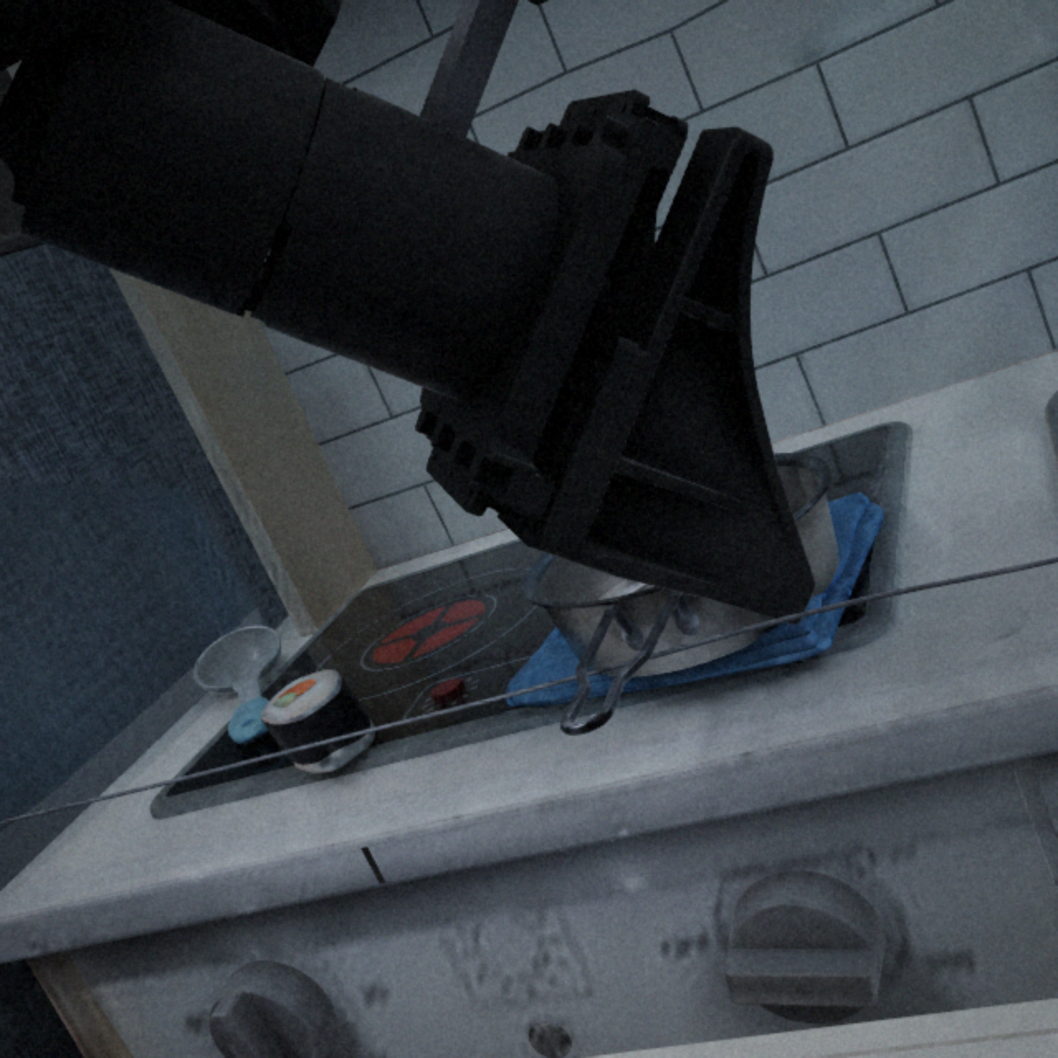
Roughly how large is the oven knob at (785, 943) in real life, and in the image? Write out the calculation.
True span ≈ 4.0 cm
Endpoints: (729, 935), (882, 958)
Span in the image = √((882 - 729)² + (958 - 935)²) = 155 px
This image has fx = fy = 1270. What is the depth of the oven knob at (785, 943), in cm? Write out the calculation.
Distance from the camera = focal length × true span / span in the image = 1270 × 4.0 / 155 = 32.8 cm
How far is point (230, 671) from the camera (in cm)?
58.2
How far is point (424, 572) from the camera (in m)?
0.612
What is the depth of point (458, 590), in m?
0.558
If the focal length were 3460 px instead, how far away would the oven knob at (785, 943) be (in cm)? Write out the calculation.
Distance from the camera = focal length × true span / span in the image = 3460 × 4.0 / 155 = 89.3 cm
